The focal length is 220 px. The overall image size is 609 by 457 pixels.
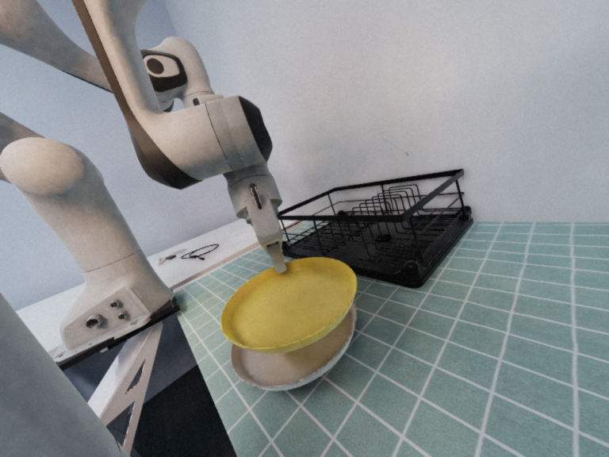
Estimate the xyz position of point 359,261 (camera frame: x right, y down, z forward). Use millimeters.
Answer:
(123, 73, 486)

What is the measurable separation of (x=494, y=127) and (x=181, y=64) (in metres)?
0.711

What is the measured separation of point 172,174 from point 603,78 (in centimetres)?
65.3

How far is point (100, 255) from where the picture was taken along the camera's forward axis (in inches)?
17.43

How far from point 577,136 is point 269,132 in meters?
0.930

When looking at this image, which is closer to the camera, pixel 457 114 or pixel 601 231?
pixel 601 231

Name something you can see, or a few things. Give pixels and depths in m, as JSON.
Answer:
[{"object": "yellow plate", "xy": [315, 297], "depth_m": 0.302}, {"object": "black dish rack", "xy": [425, 243], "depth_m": 0.473}]

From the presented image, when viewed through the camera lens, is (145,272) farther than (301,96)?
No

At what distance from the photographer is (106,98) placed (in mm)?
1107

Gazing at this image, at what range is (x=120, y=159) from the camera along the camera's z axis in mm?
1150

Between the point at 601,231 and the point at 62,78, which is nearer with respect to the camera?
the point at 601,231

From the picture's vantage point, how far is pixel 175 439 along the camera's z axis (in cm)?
100.4

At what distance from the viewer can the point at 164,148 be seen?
27.5 cm

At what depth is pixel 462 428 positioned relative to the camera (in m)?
0.186

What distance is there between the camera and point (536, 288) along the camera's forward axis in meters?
0.297

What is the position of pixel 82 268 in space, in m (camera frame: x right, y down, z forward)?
(-0.455, 0.082, 0.446)

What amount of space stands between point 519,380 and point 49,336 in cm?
103.8

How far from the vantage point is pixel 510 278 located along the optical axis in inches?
12.91
